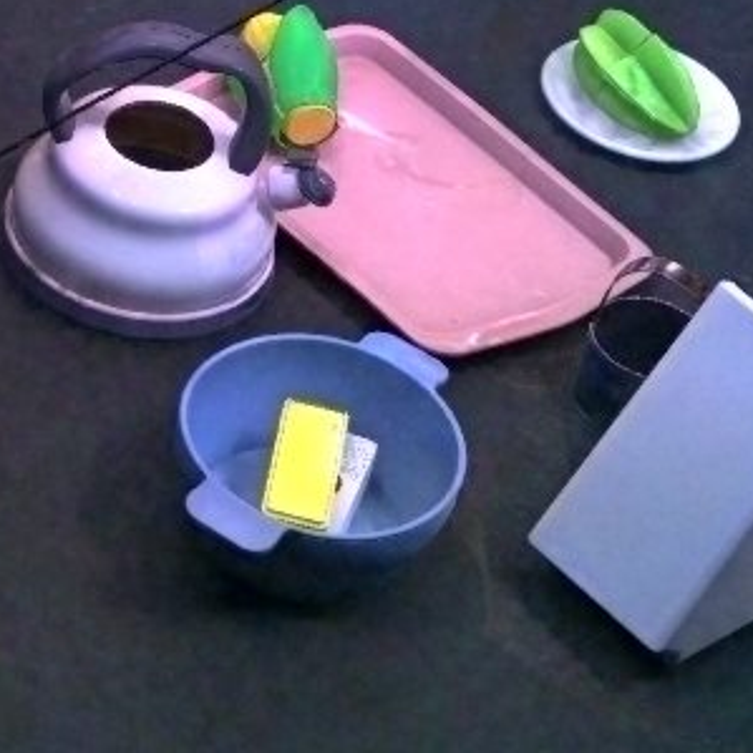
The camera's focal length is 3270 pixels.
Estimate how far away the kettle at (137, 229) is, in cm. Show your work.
True size ≈ 12.0 cm
Opposite edges: (25, 291), (261, 161)
Apparent size = √((261 − 25)² + (291 − 161)²) = 269 px
Distance = focal length × true size / apparent size = 3270 × 12.0 / 269 = 145.9 cm
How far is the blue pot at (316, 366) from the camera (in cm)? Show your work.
True size ≈ 12.0 cm
Opposite edges: (179, 472), (465, 465)
Apparent size = √((465 − 179)² + (472 − 465)²) = 286 px
Distance = focal length × true size / apparent size = 3270 × 12.0 / 286 = 137.2 cm
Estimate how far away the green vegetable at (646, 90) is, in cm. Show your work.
True size ≈ 7.5 cm
Opposite edges: (584, 27), (689, 133)
Apparent size = √((689 − 584)² + (133 − 27)²) = 149 px
Distance = focal length × true size / apparent size = 3270 × 7.5 / 149 = 164.6 cm
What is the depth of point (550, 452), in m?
1.433
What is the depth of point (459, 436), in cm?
135.1
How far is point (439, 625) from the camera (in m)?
1.340
